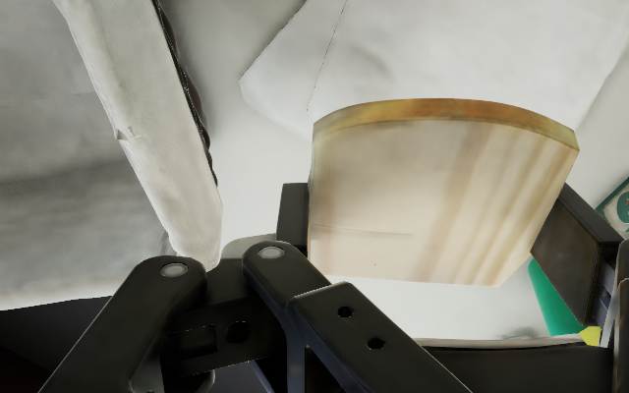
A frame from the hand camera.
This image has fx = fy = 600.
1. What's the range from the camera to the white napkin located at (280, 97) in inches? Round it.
Around 11 inches
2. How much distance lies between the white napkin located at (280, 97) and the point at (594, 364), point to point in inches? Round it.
Around 8 inches
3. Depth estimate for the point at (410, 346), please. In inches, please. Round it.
Around 3 inches
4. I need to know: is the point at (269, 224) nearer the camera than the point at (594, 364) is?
No
